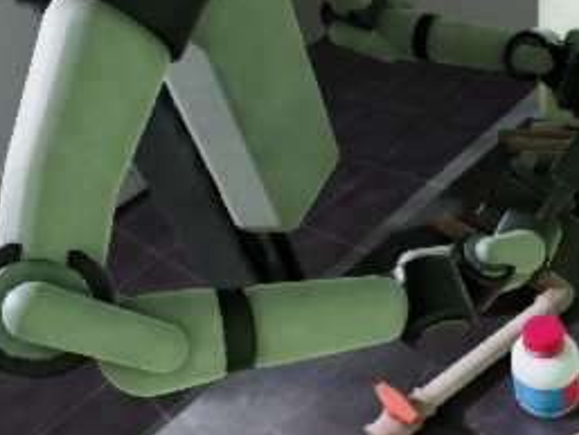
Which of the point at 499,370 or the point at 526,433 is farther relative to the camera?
the point at 499,370

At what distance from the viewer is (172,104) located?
2.415 ft

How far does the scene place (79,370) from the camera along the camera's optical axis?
2.15 meters

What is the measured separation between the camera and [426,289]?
45.9 cm

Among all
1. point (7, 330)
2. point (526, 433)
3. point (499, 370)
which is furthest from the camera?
point (499, 370)

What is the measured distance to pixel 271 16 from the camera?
26.84 inches

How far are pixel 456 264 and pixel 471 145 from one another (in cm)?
208.7

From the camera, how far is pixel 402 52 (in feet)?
3.01

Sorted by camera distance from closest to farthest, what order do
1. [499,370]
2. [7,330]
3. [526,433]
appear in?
[7,330]
[526,433]
[499,370]

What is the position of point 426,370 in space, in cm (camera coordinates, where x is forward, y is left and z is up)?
(73.7, -17.6, -19.5)

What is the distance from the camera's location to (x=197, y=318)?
41.5 centimetres

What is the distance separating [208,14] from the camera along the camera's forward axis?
59.6 centimetres

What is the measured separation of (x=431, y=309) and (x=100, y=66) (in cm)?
27.9

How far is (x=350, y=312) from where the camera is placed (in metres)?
0.44

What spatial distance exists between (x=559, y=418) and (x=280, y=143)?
0.43 m

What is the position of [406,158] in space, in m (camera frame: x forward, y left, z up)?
(2.541, -0.502, 0.237)

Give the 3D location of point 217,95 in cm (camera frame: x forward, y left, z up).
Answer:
(64.1, 6.9, 12.0)

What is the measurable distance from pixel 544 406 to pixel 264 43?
1.611ft

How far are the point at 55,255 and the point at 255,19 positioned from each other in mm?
364

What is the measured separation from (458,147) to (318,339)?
7.172ft

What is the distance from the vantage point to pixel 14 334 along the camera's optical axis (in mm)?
372
